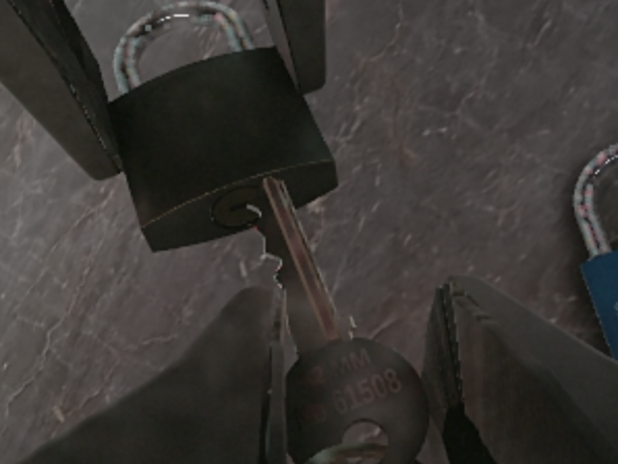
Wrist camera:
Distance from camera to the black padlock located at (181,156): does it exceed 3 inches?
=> Yes
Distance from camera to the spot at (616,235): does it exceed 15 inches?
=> No
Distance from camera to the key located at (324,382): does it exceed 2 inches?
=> Yes
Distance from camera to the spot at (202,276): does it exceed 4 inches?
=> Yes
